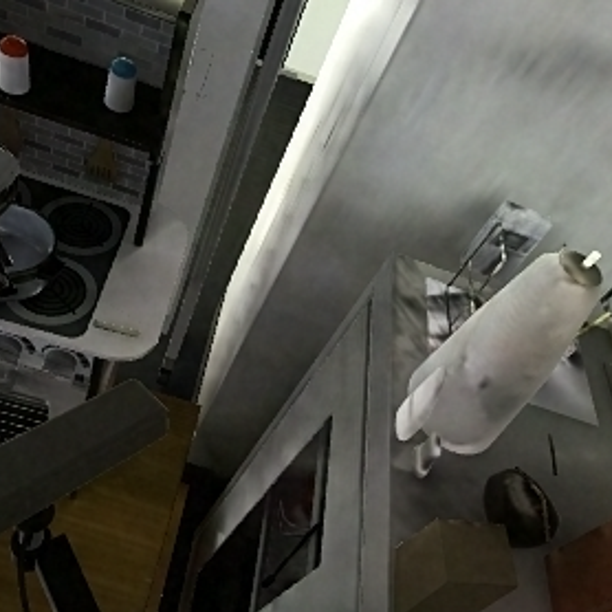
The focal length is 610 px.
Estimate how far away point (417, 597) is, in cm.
45.4
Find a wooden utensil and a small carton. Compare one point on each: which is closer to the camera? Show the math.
Wooden utensil: at (97, 164), depth ~ 88.6 cm
Small carton: at (454, 555), depth ~ 44.1 cm
Depths: 44.1 < 88.6
Closer to the camera: small carton
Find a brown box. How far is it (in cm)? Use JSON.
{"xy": [580, 597], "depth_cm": 50.1}
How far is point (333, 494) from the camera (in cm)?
67.5
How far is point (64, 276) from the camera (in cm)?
82.4
